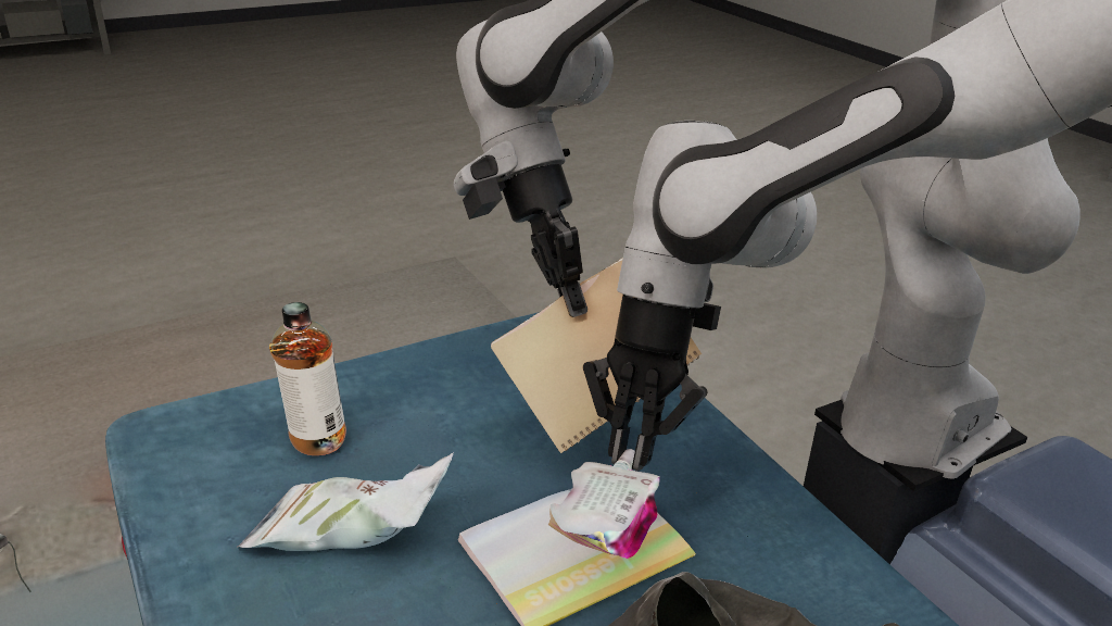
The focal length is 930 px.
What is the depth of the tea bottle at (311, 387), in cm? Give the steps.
True span ≈ 6.5 cm
Edge pixels: (281, 393), (338, 383)
Span in the image = √((338 − 281)² + (393 − 383)²) = 58 px
Depth = focal length × true span / span in the image = 930 × 6.5 / 58 = 104.2 cm
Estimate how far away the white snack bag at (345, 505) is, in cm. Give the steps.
True span ≈ 7.9 cm
Edge pixels: (340, 477), (355, 548)
Span in the image = √((355 − 340)² + (548 − 477)²) = 73 px
Depth = focal length × true span / span in the image = 930 × 7.9 / 73 = 100.6 cm
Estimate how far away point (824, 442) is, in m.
1.211
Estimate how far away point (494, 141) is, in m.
1.057
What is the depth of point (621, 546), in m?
0.846
